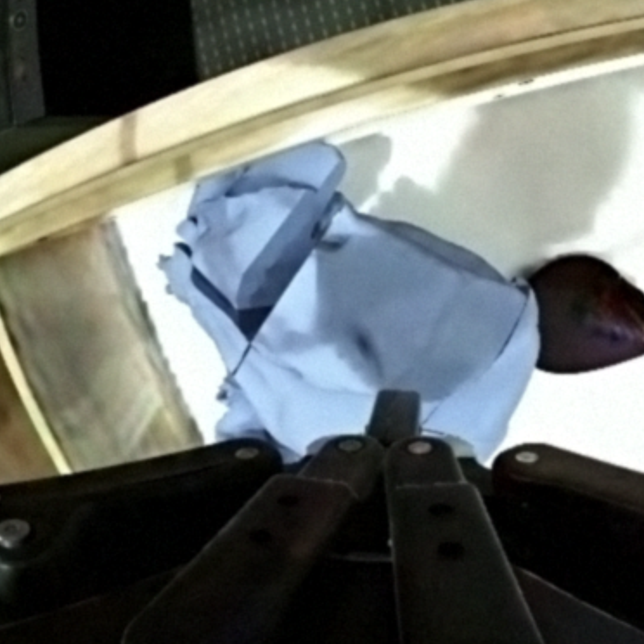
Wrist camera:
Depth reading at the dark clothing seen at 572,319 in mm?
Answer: 305
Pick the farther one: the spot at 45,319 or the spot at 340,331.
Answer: spot at 45,319
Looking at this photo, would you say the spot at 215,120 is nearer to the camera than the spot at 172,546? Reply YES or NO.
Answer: NO
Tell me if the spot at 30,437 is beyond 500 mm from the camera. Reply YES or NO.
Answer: NO
